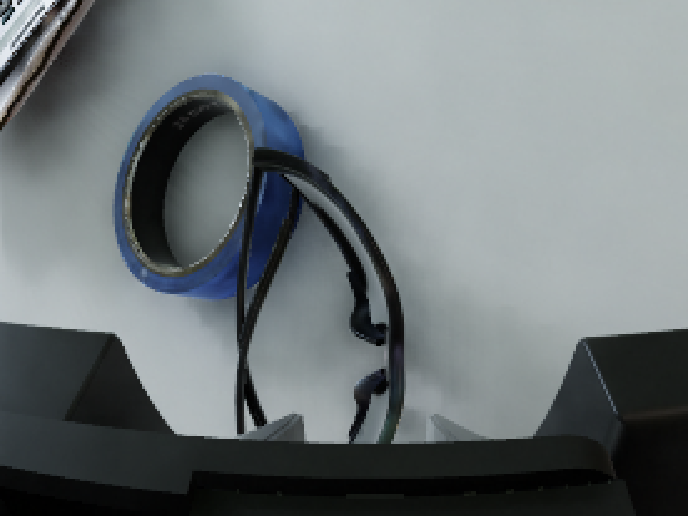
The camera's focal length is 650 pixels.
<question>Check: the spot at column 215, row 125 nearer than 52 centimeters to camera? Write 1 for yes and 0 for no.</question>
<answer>1</answer>
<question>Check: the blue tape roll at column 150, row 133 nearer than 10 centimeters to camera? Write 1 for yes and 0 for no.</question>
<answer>0</answer>
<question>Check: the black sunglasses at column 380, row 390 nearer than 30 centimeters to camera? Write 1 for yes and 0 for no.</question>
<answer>1</answer>
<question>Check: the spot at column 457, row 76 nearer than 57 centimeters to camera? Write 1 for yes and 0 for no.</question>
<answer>1</answer>
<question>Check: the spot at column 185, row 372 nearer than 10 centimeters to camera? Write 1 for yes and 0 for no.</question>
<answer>0</answer>
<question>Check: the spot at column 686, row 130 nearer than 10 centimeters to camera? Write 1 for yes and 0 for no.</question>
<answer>0</answer>
